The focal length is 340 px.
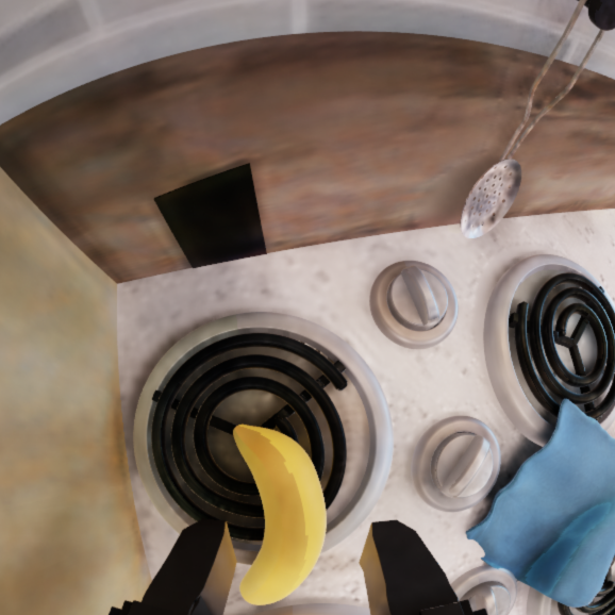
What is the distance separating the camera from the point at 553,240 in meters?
0.212

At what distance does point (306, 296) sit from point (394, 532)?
0.135 meters

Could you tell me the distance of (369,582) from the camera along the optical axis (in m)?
0.079

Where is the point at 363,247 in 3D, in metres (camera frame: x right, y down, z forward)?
(0.034, -0.037, 0.206)

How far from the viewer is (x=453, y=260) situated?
0.668 feet

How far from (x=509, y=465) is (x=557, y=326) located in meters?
0.089

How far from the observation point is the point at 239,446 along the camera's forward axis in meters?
0.134

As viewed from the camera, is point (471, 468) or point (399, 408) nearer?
point (471, 468)

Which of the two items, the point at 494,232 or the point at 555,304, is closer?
the point at 555,304

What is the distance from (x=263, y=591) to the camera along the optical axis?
0.346 ft

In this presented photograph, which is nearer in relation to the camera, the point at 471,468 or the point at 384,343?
the point at 471,468

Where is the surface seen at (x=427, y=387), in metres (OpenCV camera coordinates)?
(0.066, 0.044, 0.176)

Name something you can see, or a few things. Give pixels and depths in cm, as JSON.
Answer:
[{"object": "yellow banana", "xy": [277, 467], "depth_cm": 12.1}, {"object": "stove knob", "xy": [466, 464], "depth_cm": 14.3}, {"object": "blue cloth", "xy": [566, 521], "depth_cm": 13.3}, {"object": "hanging metal strainer spoon", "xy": [503, 208], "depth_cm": 17.7}]

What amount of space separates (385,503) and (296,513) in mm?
66

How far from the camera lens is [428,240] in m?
0.208

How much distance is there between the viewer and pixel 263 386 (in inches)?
6.18

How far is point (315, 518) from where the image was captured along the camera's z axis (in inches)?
4.50

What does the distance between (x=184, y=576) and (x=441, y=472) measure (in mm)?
131
